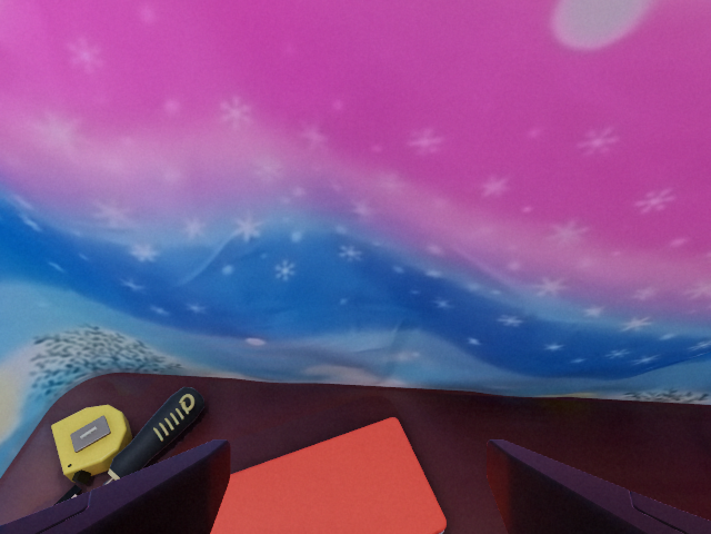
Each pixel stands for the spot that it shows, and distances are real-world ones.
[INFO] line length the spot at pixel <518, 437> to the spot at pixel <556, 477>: 37.8 cm
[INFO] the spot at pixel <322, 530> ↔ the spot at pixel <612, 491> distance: 30.4 cm
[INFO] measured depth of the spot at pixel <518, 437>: 39.2 cm
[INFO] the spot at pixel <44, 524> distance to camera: 5.1 cm
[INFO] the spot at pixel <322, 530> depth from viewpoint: 30.1 cm
